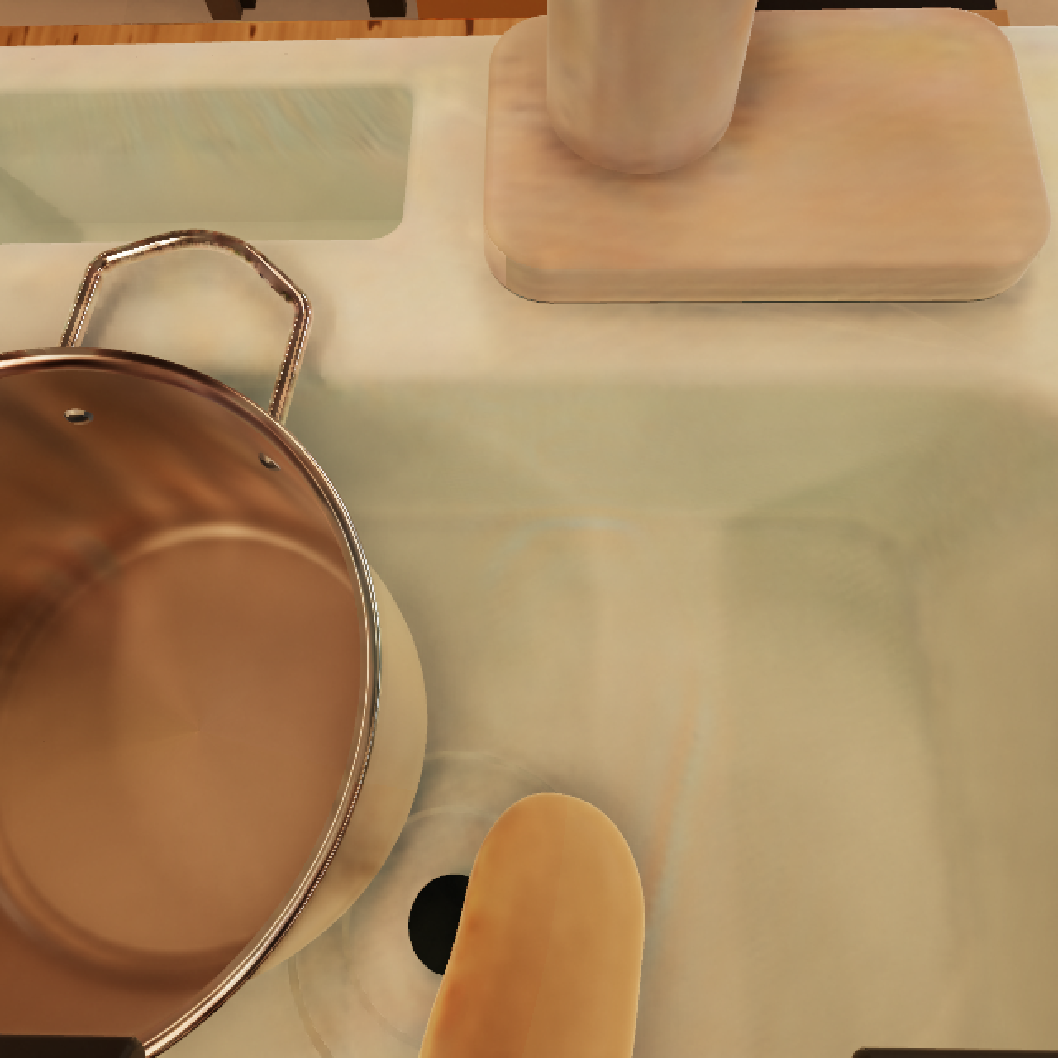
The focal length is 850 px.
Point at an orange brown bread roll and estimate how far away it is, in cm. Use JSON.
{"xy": [569, 982], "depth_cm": 12.8}
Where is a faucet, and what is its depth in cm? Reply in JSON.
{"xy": [832, 98], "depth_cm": 13.5}
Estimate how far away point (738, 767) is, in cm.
16.5
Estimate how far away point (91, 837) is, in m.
0.162
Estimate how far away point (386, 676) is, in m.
0.124
